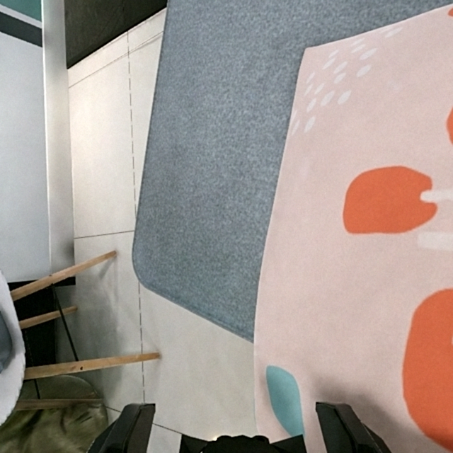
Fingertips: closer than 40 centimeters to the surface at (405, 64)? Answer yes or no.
yes
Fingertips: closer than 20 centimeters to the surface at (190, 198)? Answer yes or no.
no
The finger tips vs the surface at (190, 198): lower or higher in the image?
lower
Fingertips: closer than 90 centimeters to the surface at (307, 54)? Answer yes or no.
yes
